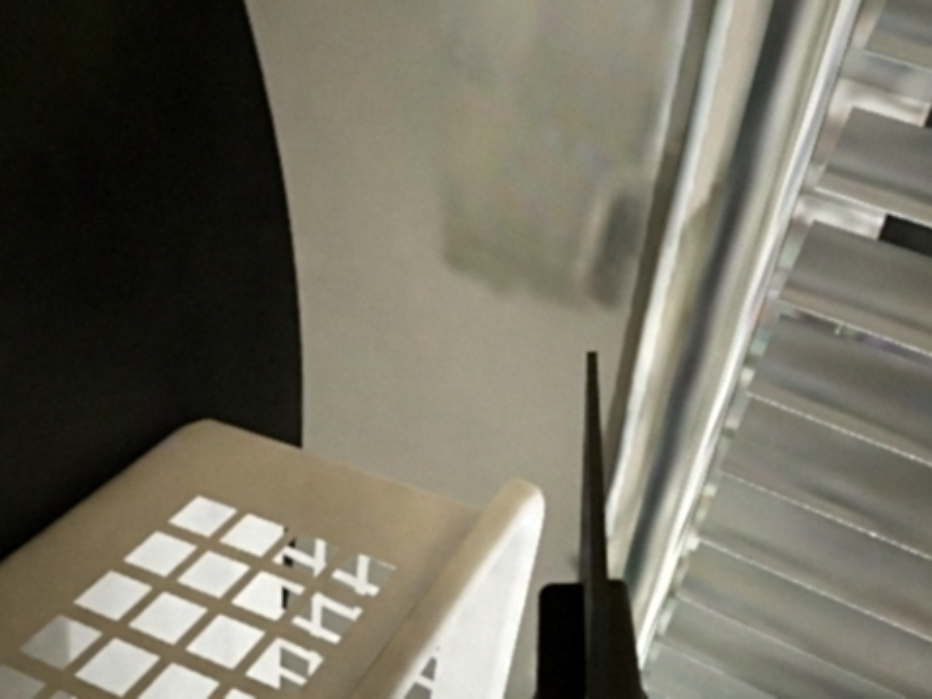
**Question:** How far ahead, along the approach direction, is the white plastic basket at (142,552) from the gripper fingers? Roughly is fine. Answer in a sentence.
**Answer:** Ignoring sideways offset, the white plastic basket at (142,552) is ahead of the fingertips along the approach axis by 17 centimeters.

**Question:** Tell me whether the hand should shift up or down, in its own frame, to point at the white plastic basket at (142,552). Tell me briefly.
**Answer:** Shift down.

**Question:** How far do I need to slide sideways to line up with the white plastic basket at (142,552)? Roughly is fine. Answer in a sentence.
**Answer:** The lateral shift required before the jaws line up with the white plastic basket at (142,552) is 14 centimeters to the left.

